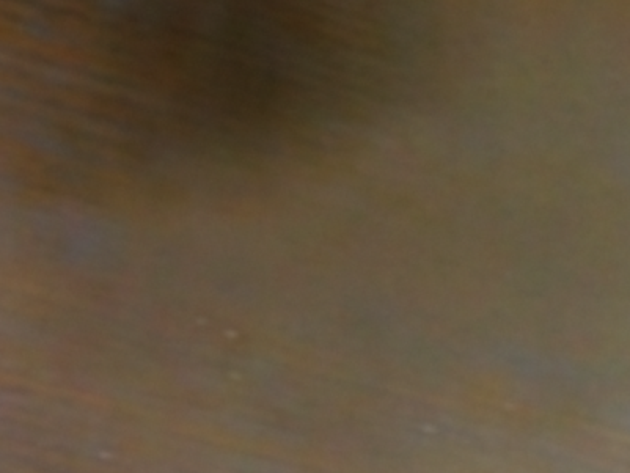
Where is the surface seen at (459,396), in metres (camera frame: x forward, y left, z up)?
(0.162, -0.016, -0.018)

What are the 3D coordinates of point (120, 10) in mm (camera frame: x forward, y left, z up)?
(159, 20, 24)

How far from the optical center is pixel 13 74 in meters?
0.161

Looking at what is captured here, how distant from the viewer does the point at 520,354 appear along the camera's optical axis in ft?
0.525

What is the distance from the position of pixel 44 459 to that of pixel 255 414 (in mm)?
24

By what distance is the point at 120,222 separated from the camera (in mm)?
163

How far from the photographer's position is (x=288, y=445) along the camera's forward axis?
165 millimetres

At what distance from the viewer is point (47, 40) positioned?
0.160 m

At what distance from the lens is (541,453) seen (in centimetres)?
16.2

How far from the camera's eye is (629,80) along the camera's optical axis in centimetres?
15.3

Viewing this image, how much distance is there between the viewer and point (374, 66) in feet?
0.513

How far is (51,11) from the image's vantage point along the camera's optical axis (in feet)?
0.524

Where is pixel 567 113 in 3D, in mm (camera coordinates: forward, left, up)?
(155, -27, 13)

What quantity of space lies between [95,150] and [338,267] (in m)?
0.029
